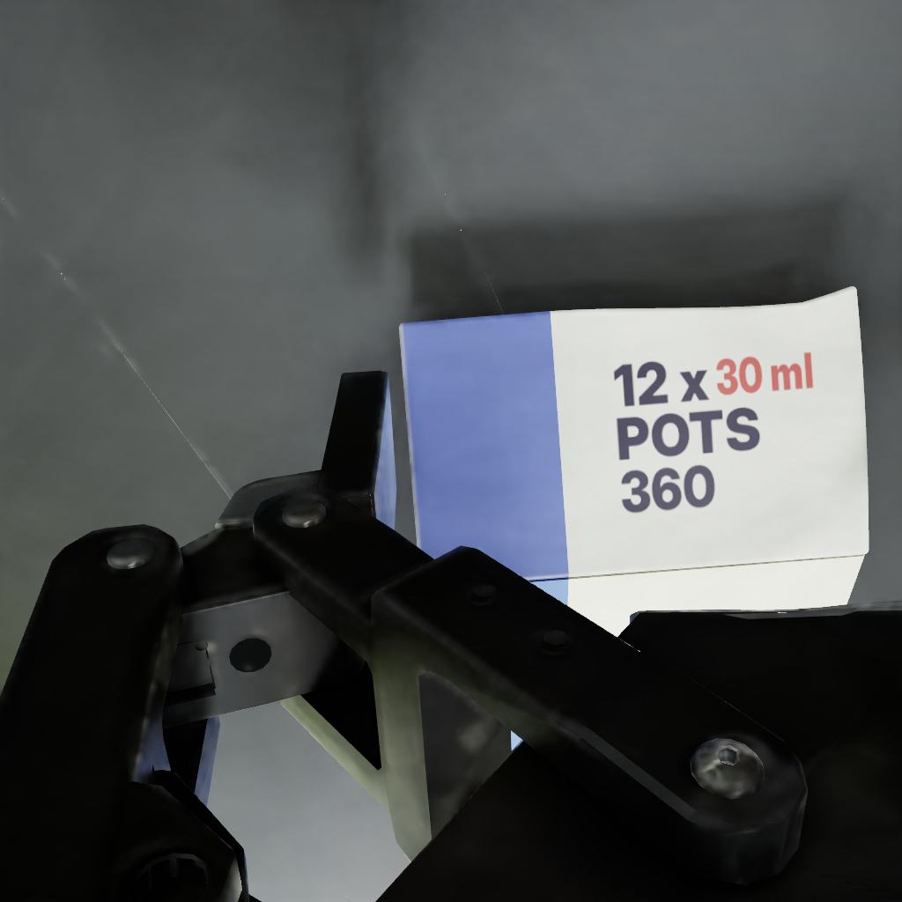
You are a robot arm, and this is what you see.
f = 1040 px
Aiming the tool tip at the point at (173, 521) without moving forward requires 92 millimeters left and 46 millimeters down.
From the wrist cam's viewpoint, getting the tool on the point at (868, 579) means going down.
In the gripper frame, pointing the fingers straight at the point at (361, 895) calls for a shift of 66 millimeters left and 254 millimeters down.
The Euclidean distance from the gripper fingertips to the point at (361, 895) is 279 millimeters.
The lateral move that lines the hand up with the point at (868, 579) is 65 millimeters right.
